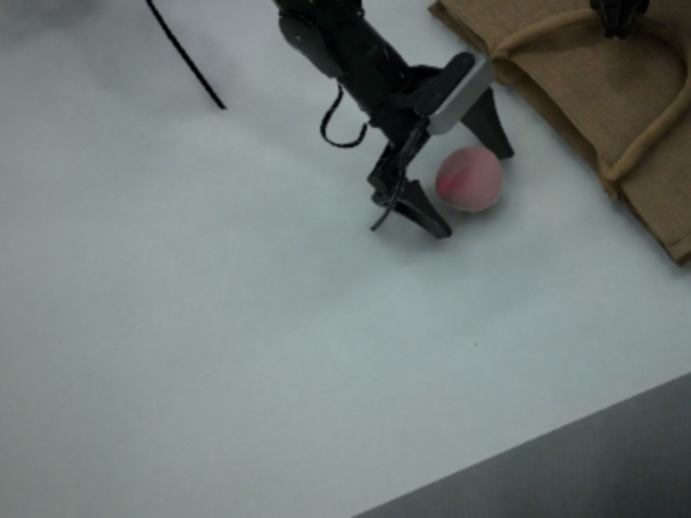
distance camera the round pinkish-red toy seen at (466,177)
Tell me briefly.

Looking through the camera, the round pinkish-red toy seen at (466,177) is about 9.1 ft away.

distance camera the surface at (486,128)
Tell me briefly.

Looking through the camera, the surface at (486,128) is about 9.2 ft away.

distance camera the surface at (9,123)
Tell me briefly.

Looking through the camera, the surface at (9,123) is about 9.4 ft away.

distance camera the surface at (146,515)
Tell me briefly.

Looking through the camera, the surface at (146,515) is about 8.6 ft away.

